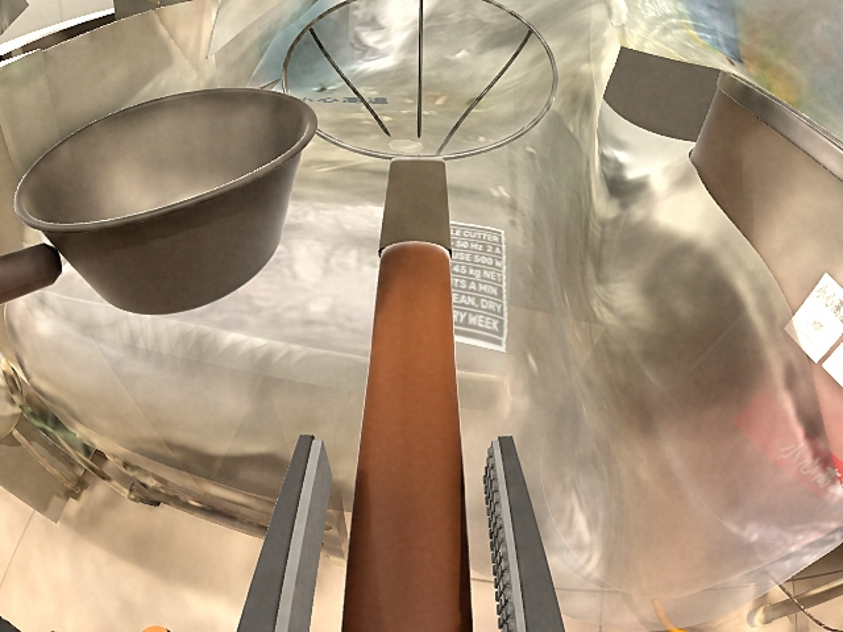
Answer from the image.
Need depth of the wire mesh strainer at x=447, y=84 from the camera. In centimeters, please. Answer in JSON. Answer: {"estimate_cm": 36.7}
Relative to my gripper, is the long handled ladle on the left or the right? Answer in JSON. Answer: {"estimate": "left"}
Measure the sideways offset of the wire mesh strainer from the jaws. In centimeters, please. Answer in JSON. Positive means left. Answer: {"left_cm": -2.9}
